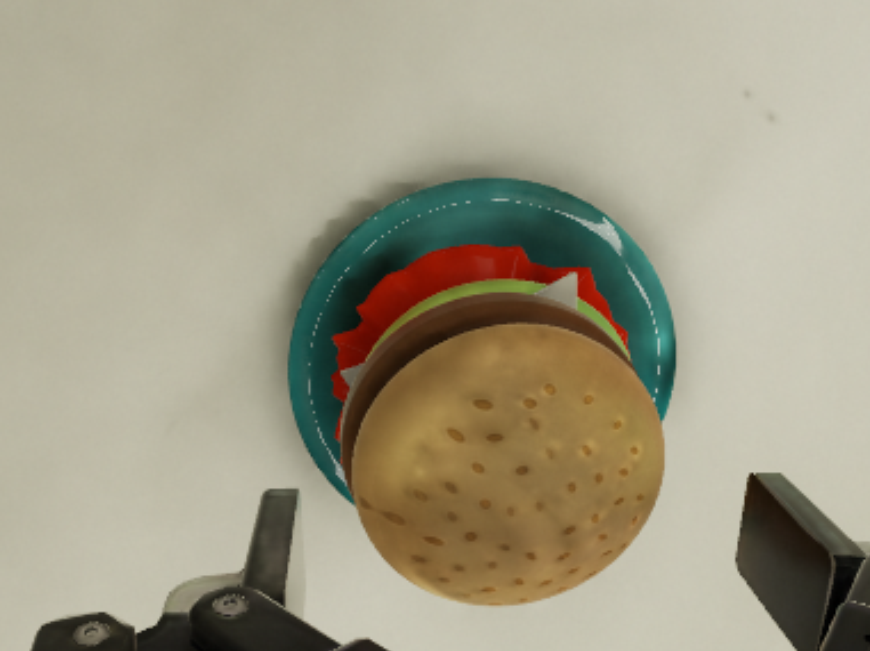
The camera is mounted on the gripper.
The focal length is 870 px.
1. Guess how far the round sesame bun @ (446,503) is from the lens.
about 162 millimetres
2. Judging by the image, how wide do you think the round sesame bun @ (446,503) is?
about 61 millimetres
